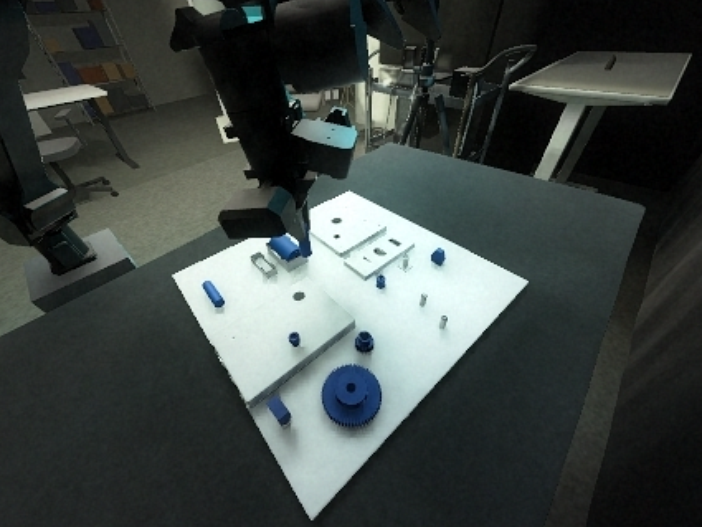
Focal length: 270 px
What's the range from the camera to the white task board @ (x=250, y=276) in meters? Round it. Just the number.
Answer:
0.42
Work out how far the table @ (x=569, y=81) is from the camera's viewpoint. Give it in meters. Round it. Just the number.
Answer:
1.32
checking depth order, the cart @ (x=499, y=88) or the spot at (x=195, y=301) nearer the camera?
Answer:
spot at (x=195, y=301)
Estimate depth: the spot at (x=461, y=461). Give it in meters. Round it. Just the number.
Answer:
0.25
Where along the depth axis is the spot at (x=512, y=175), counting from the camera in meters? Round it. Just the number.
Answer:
0.65
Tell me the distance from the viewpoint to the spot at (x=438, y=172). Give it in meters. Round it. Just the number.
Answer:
0.68
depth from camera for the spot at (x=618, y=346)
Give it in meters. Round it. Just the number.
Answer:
1.27
